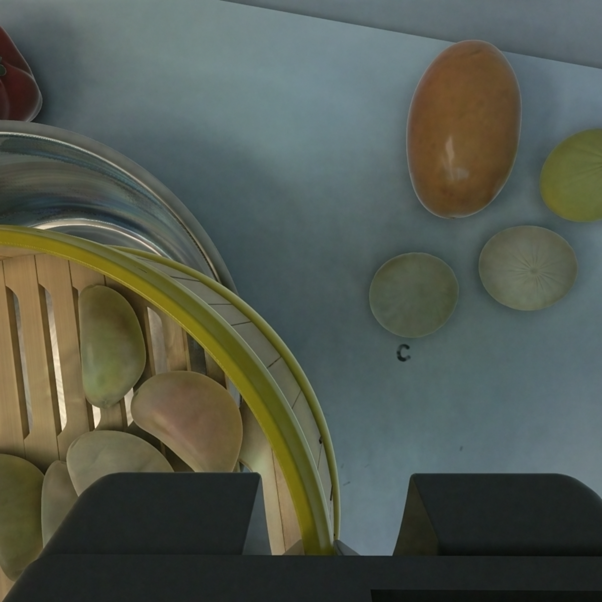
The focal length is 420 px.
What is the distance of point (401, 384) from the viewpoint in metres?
0.28

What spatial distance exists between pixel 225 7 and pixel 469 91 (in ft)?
0.58

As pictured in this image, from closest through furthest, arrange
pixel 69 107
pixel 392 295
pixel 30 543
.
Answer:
1. pixel 30 543
2. pixel 392 295
3. pixel 69 107

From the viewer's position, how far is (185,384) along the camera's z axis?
0.14 meters

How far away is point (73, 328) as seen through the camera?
16.2cm

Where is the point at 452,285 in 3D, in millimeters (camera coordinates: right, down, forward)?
(85, -9, 232)

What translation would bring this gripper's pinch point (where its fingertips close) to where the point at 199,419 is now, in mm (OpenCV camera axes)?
(-39, -47, -8)

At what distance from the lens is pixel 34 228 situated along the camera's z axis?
12.9 centimetres

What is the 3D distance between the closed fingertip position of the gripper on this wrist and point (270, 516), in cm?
2.1

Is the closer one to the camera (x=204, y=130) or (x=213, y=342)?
(x=213, y=342)

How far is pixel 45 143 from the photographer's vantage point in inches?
8.62

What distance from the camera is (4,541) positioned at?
0.14 meters

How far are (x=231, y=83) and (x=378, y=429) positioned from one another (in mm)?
253

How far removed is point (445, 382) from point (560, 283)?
0.09m

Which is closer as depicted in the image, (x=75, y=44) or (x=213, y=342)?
(x=213, y=342)

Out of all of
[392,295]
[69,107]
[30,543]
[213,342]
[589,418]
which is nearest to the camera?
[213,342]

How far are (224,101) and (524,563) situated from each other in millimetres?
299

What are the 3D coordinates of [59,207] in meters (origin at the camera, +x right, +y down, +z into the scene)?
(-0.164, -0.064, 0.282)

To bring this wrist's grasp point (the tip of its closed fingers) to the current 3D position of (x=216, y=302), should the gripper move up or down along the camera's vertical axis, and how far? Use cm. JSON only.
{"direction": "up", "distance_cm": 8.5}

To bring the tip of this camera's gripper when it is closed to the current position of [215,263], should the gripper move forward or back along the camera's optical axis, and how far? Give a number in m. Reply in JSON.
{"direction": "forward", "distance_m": 0.067}

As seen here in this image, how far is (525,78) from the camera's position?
0.27 metres

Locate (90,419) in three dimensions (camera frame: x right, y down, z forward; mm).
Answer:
(-82, 46, 162)

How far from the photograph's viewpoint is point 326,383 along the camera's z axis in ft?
0.92

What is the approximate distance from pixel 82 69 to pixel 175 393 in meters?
0.27

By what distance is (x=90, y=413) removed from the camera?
0.16 meters

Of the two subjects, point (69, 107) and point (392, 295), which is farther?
point (69, 107)

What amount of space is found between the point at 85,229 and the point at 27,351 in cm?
14.8
